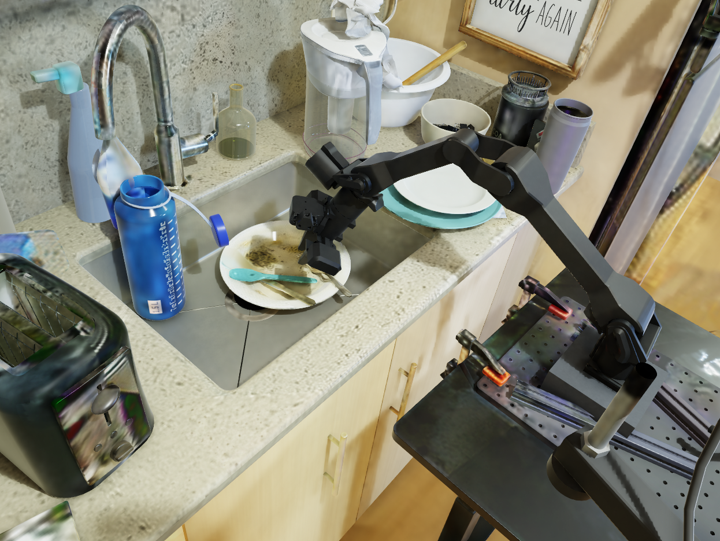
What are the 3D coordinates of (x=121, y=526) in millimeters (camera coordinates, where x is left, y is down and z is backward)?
(271, 290, -663)

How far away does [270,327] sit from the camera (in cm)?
111.8

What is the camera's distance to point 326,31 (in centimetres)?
116.6

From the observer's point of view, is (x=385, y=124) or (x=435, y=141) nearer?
(x=435, y=141)

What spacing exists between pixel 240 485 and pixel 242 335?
334 mm

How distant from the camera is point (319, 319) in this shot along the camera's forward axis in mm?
1146

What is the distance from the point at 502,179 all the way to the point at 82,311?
0.549 metres

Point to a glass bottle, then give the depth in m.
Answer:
(241, 127), 1.179 m

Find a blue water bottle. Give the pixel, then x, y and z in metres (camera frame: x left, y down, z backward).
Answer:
[149,217], at (0.339, -0.085, -0.940)

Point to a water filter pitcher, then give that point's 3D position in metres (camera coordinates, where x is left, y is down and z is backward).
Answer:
(329,85), at (0.058, -0.355, -1.123)

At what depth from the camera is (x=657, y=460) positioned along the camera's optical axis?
85.4cm

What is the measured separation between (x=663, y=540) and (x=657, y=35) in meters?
1.124

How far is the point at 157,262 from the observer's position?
100.2cm

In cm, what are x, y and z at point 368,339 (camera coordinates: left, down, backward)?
(-1.3, 10.7, -90.5)

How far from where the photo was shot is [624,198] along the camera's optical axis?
141.6 cm

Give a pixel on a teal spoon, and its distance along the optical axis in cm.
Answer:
(237, 275), 117.2 cm

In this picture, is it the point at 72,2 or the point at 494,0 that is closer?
the point at 72,2

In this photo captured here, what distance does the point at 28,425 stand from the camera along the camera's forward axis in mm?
572

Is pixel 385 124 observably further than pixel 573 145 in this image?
Yes

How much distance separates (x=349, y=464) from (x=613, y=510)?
95.1 centimetres

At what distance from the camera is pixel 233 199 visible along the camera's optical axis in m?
1.217
